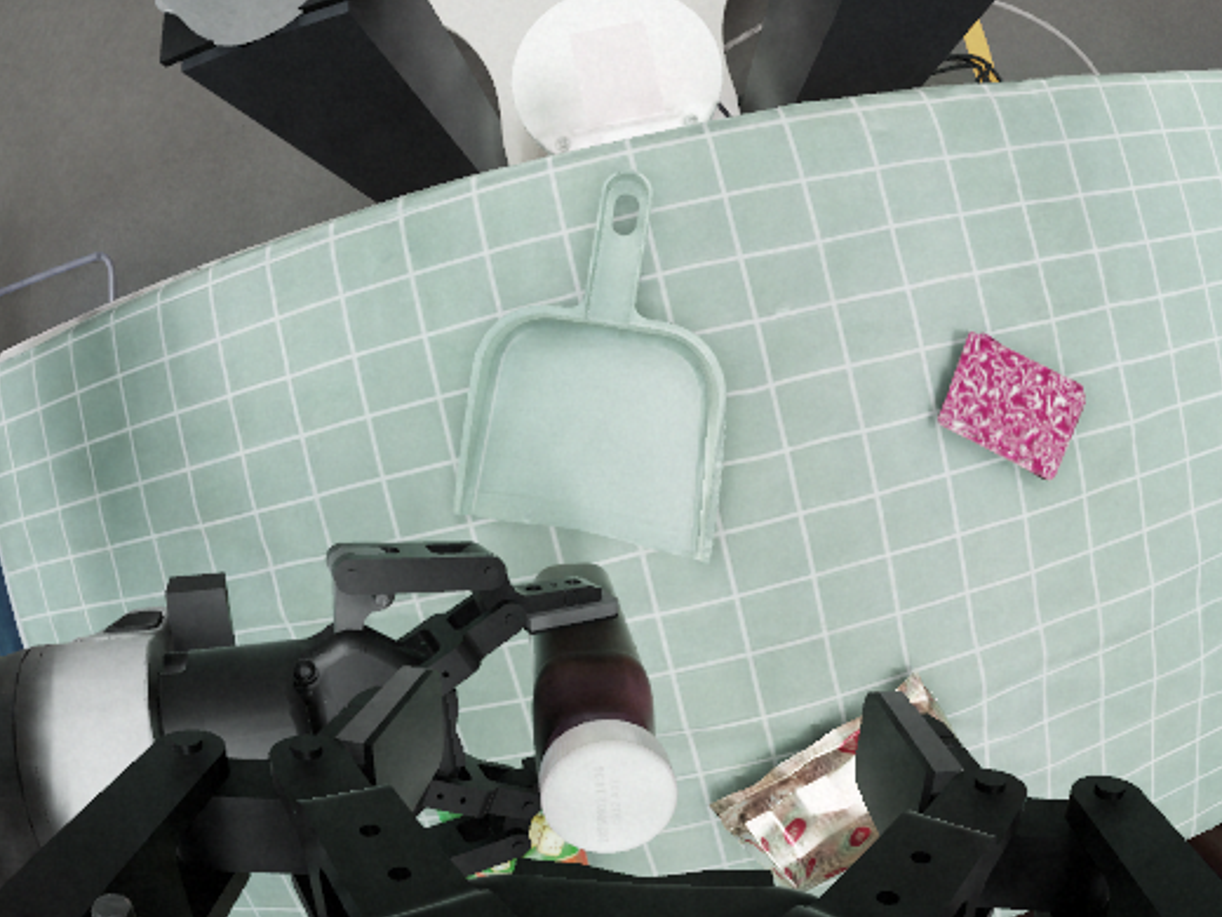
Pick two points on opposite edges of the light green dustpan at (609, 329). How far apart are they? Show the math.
Actual size ≈ 20.5 cm
Edges: (581, 531), (632, 169)
Apparent size = √((632 - 581)² + (531 - 169)²) = 366 px
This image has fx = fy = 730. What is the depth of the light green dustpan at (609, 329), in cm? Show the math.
Depth = focal length · actual size / apparent size = 730 · 20.5 / 366 = 40.9 cm
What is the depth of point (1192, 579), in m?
0.43
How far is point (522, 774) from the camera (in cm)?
26.5
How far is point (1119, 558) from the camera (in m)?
0.43
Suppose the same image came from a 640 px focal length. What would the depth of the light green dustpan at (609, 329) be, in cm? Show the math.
Depth = focal length · actual size / apparent size = 640 · 20.5 / 366 = 35.8 cm
